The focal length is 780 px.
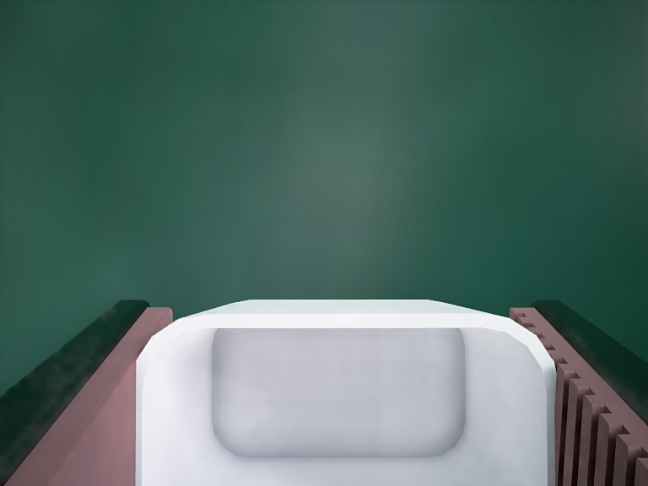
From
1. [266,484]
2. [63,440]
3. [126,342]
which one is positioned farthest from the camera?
[266,484]

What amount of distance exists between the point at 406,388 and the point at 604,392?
54 mm

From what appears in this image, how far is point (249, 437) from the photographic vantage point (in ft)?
0.401

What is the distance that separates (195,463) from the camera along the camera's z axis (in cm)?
10.5

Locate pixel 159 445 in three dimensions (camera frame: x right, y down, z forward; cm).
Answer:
(-1.8, 2.2, 8.6)

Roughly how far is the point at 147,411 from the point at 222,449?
1.70 inches

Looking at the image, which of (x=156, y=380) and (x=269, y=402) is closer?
(x=156, y=380)

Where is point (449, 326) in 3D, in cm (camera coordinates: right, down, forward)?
(1.3, 0.9, 7.9)

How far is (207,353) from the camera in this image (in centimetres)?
11.8

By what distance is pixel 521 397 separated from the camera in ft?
0.290

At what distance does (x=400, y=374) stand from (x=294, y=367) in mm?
17

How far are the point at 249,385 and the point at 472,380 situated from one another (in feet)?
0.113

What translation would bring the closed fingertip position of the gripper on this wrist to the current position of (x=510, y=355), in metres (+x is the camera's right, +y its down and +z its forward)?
(0.020, -0.004, -0.010)

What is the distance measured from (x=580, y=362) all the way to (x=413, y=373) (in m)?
0.047

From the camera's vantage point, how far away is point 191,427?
0.105 metres

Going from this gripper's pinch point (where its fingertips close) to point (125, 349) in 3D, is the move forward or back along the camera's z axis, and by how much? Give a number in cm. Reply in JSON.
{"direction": "back", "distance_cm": 1.9}

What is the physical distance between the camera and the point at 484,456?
0.106 m

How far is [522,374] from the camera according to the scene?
87 mm

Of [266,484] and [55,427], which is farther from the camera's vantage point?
[266,484]

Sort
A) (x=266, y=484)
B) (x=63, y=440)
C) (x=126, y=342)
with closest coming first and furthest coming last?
1. (x=63, y=440)
2. (x=126, y=342)
3. (x=266, y=484)

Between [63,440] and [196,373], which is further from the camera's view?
[196,373]

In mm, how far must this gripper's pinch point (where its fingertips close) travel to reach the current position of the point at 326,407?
23

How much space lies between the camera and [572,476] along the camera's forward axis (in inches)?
2.89

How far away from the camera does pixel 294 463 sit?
0.391ft

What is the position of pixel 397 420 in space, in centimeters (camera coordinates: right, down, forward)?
(1.2, 2.8, 12.2)

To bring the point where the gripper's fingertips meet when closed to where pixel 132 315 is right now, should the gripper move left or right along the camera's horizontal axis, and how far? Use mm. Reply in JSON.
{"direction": "left", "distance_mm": 25}
